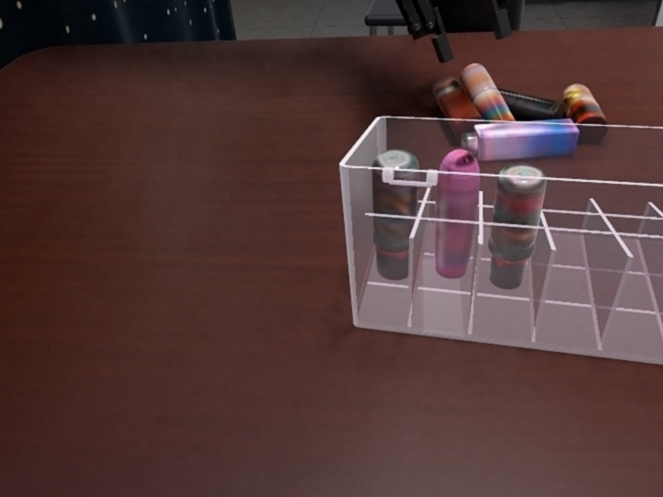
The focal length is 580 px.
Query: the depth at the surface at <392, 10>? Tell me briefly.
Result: Approximately 158.9 cm.
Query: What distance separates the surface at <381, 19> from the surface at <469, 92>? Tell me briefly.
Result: Just about 124.1 cm.
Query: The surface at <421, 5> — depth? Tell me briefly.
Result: It's roughly 41.6 cm from the lens.
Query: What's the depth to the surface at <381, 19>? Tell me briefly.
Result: Roughly 156.5 cm.
